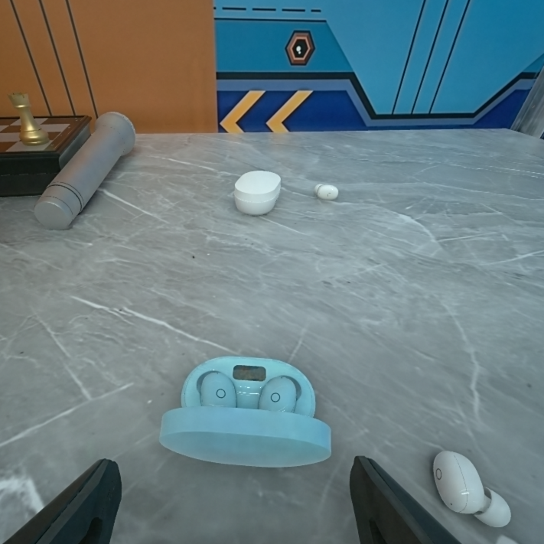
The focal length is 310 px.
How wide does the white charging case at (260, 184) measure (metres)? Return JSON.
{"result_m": 0.043}
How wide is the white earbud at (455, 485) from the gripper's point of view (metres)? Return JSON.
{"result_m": 0.015}
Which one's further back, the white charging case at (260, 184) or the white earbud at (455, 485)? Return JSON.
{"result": "white charging case"}
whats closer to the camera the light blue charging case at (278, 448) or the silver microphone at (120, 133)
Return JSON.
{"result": "light blue charging case"}
